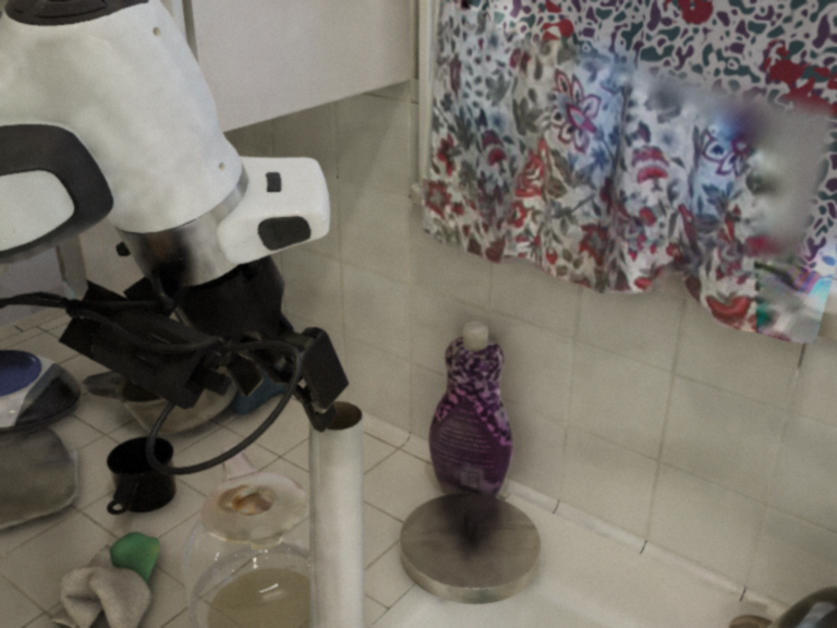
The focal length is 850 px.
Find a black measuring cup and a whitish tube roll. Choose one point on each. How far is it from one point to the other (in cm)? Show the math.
Black measuring cup: at (144, 482), depth ≈ 99.9 cm
Whitish tube roll: at (332, 466), depth ≈ 71.2 cm
Difference in the image plane ≈ 25.9 cm
Depth difference = 99.9 - 71.2 = 28.7 cm
Total distance = √(difference in the image plane² + depth difference²) = √(25.9² + 28.7²) = 38.7 cm
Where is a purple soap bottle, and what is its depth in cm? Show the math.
Location: (470, 402)
Edges: (435, 409), (505, 409)
Span in the image = 505 - 435 = 70 px
Actual span ≈ 8.3 cm
Depth = focal length × actual span / span in the image = 850 × 8.3 / 70 = 100.8 cm
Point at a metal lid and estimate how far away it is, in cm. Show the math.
Location: (495, 536)
Edges: (400, 548), (540, 548)
Span in the image = 540 - 400 = 140 px
Actual span ≈ 15.5 cm
Depth = focal length × actual span / span in the image = 850 × 15.5 / 140 = 94.1 cm
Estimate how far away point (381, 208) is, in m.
1.032
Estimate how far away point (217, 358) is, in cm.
49.5
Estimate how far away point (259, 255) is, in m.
0.533
